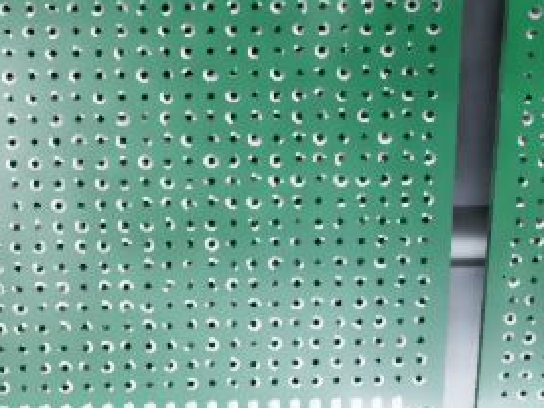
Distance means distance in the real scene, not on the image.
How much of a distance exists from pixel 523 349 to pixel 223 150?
0.152 ft

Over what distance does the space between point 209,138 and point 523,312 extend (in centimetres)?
4.5

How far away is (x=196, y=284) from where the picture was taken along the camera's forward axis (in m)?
0.14

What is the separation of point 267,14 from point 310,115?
0.01 meters

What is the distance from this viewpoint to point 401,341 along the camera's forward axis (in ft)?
0.47

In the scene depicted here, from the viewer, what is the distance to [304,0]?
131 millimetres

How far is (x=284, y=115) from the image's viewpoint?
0.13 metres

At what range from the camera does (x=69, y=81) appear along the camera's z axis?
130 mm

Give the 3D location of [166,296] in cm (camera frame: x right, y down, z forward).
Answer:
(-1.3, 1.1, 13.8)

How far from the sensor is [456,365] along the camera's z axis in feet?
0.50

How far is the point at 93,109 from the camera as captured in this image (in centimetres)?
13.2

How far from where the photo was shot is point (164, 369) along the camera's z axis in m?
0.14

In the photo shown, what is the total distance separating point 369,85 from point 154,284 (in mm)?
34

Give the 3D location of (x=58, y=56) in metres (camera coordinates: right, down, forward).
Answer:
(-0.024, -0.017, 0.129)
